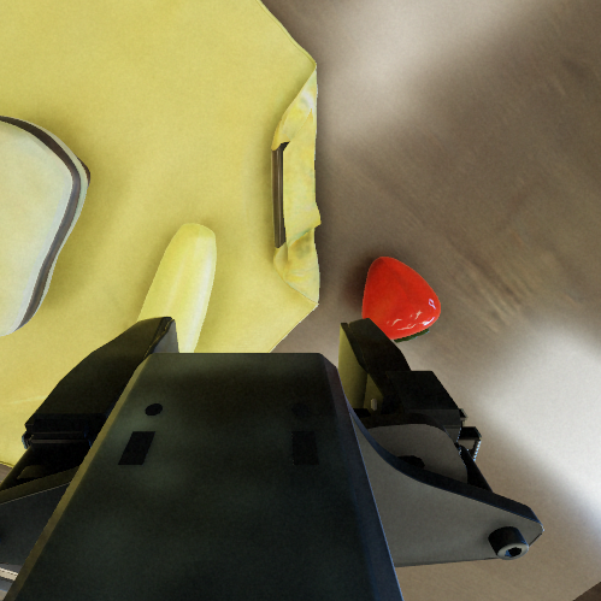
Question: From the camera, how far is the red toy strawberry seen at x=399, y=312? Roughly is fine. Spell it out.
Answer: eighteen centimetres

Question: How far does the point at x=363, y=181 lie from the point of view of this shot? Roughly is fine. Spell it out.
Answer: nineteen centimetres

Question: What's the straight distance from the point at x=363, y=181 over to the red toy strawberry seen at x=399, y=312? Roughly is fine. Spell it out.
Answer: seven centimetres

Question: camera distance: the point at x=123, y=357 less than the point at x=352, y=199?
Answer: yep

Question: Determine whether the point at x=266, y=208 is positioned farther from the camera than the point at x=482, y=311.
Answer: nope

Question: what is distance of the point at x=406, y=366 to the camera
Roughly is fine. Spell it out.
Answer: nine centimetres

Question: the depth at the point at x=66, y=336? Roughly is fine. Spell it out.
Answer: nineteen centimetres

